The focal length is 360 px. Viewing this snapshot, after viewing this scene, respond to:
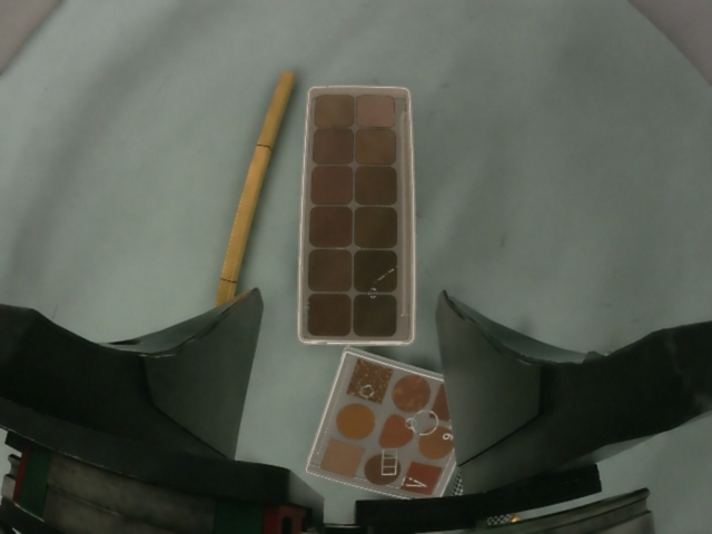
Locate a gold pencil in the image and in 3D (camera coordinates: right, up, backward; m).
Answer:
(256, 168), at (-0.049, 0.048, -0.167)

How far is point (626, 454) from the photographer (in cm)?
15.9

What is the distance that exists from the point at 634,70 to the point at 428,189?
0.200 m

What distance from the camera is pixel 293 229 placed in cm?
17.1

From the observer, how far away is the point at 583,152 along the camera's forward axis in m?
0.175

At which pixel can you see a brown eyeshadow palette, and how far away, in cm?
(347, 248), 15.8 cm

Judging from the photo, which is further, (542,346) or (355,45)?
(355,45)

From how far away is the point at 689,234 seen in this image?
17.1 centimetres

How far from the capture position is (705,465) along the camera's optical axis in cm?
15.6

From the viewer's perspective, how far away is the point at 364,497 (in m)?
0.160

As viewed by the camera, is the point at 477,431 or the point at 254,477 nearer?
the point at 254,477

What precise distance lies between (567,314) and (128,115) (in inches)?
11.00

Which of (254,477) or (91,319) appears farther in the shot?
(91,319)

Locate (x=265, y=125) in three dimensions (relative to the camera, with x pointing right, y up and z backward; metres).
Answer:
(-0.046, 0.072, -0.169)

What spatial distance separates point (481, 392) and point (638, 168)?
191 millimetres

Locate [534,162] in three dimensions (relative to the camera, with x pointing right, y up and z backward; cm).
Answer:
(9.7, 5.7, -17.4)

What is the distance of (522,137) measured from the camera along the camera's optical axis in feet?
0.575

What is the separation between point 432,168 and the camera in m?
0.174

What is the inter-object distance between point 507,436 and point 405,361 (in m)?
0.090
